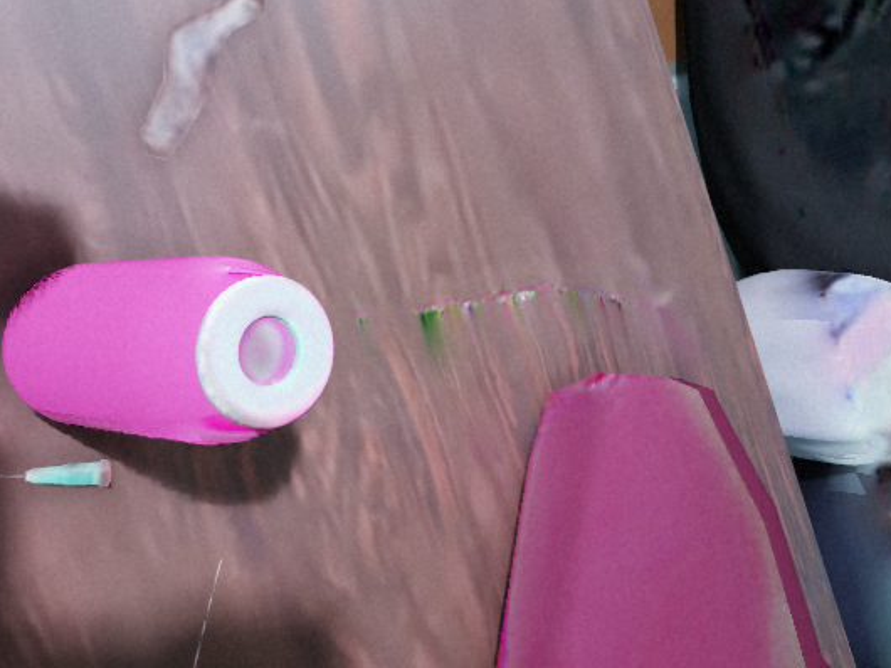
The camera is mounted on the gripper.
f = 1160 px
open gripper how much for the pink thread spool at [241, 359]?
39 millimetres
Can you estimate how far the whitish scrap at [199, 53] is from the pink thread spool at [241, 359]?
135 millimetres
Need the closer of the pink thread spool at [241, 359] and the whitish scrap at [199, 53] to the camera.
the pink thread spool
